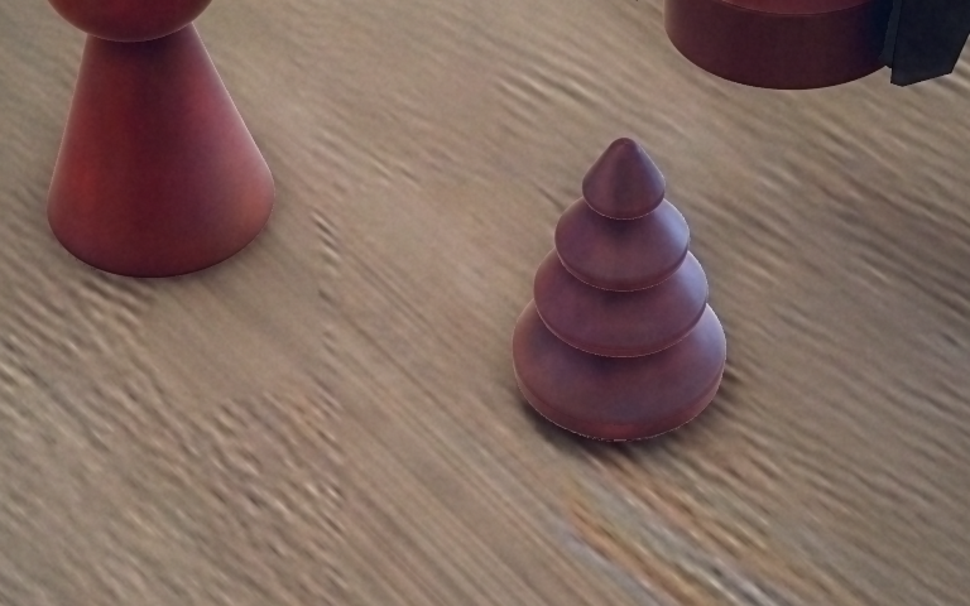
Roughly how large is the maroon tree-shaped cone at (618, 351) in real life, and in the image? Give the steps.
Actual size: about 4.0 cm
Endpoints: (569, 204), (647, 438)
Size in pixels = sqrt((647 - 569)^2 + (438 - 204)^2) = 247 px
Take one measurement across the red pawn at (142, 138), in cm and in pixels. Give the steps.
Actual size: about 3.2 cm
Endpoints: (62, 138), (252, 138)
Size in pixels = 252 - 62 = 190 px
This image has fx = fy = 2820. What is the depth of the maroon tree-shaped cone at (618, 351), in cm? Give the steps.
Depth = focal length * actual size / size in pixels = 2820 * 4.0 / 247 = 45.7 cm
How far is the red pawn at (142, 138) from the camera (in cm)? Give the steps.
Depth = focal length * actual size / size in pixels = 2820 * 3.2 / 190 = 47.5 cm
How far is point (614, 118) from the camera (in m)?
0.509
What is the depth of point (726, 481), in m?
0.446
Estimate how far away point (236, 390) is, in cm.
46.2
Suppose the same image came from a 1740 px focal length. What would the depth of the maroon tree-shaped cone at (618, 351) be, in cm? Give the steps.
Depth = focal length * actual size / size in pixels = 1740 * 4.0 / 247 = 28.2 cm
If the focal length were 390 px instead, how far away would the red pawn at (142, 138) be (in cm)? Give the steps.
Depth = focal length * actual size / size in pixels = 390 * 3.2 / 190 = 6.6 cm
